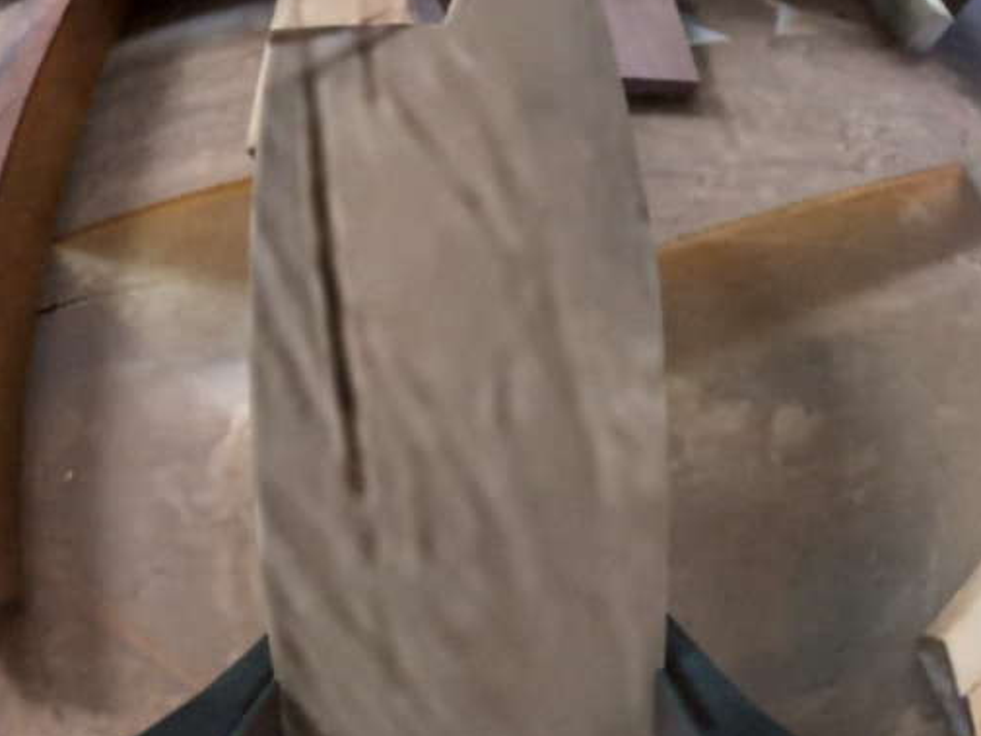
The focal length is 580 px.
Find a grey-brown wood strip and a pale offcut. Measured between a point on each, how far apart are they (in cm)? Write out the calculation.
Grey-brown wood strip: at (471, 288), depth ≈ 7.5 cm
Pale offcut: at (978, 709), depth ≈ 15.4 cm
Offset in the image plane ≈ 22.7 cm
Depth offset = 15.4 - 7.5 = 7.9 cm
Straight-line distance = sqrt(offset in the image plane^2 + depth offset^2) = sqrt(22.7^2 + 7.9^2) = 24.0 cm
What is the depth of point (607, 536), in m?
0.07
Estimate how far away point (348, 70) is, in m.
0.08
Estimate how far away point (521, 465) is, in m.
0.07
